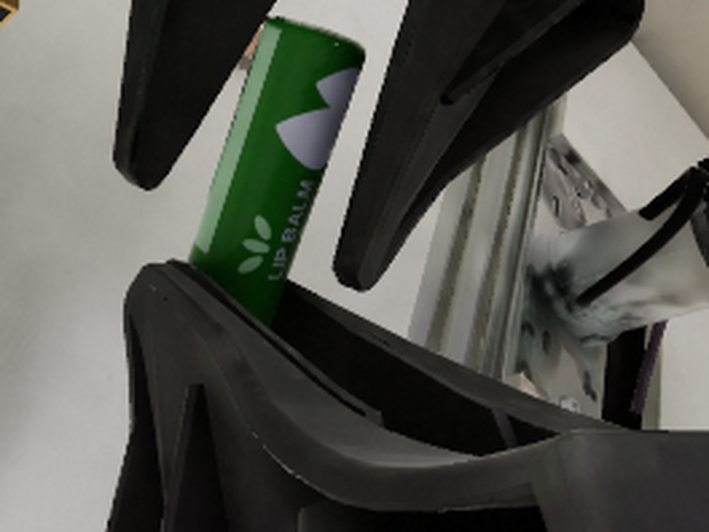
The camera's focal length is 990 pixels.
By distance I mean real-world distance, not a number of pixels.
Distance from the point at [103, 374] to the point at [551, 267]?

0.332 meters

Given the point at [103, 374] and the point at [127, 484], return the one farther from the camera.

the point at [103, 374]

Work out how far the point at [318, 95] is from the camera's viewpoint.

0.169 meters

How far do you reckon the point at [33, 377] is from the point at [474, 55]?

0.203 meters

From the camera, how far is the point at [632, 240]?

0.578 meters

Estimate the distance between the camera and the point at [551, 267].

0.602 meters

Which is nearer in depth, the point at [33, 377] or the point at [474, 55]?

the point at [474, 55]

